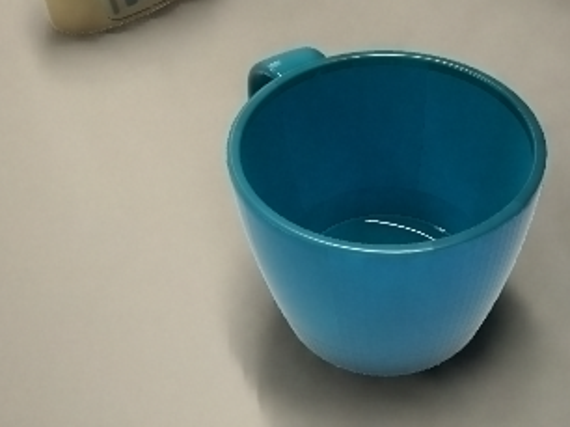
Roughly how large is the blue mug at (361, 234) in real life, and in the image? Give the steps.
True size ≈ 6.4 cm
Edge pixels: (322, 357), (420, 52)
Apparent size = √((420 − 322)² + (357 − 52)²) = 320 px
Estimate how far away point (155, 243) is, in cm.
21.1
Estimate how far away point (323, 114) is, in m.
0.198
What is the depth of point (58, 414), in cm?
17.5
